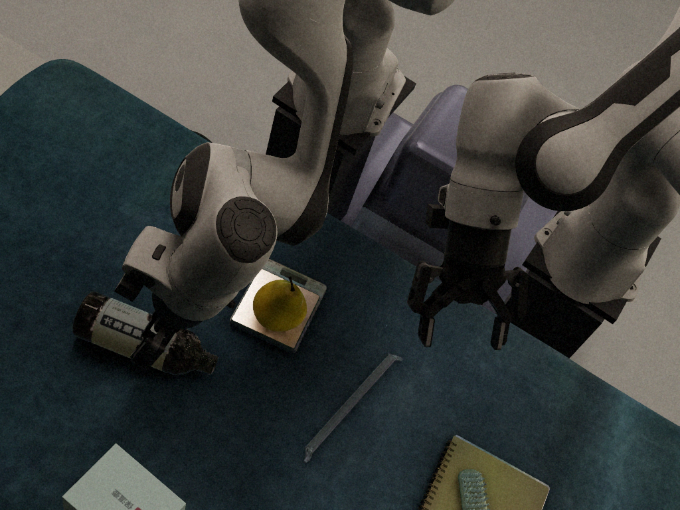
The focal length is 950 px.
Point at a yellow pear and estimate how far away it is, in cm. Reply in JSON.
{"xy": [277, 299], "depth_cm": 129.7}
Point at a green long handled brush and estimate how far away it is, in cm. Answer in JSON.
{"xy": [467, 484], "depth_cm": 127.7}
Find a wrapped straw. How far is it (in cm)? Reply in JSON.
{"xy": [372, 378], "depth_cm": 134.8}
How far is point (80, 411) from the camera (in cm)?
124.7
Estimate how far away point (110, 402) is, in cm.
126.2
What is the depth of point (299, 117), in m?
1.585
